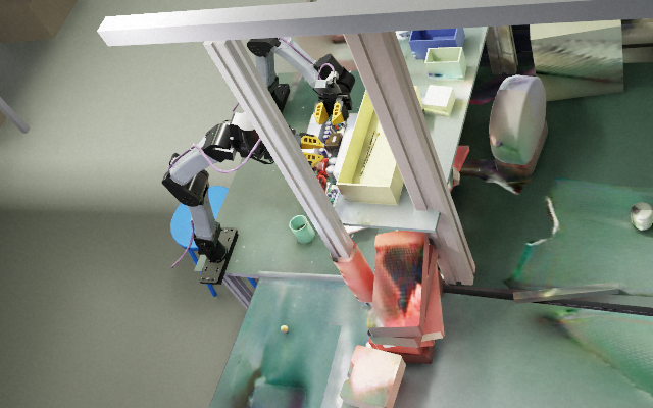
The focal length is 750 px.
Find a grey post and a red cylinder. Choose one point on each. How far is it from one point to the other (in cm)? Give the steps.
Grey post: at (407, 113), depth ≈ 149.2 cm
Red cylinder: at (359, 287), depth ≈ 196.6 cm
Offset in the image plane ≈ 40.4 cm
Depth offset = 196.6 - 149.2 = 47.4 cm
Distance = sqrt(offset in the image plane^2 + depth offset^2) = sqrt(40.4^2 + 47.4^2) = 62.3 cm
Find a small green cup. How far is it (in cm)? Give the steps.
Position in the image: (299, 220)
Edge pixels: (294, 217), (310, 240)
Size in the image = sqrt((310 - 294)^2 + (240 - 217)^2) = 28 px
Real size ≈ 8.6 cm
Distance = focal length * real size / size in the image = 750 * 8.6 / 28 = 230.4 cm
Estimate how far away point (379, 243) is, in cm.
186.4
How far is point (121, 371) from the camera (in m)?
3.155
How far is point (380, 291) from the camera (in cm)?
178.4
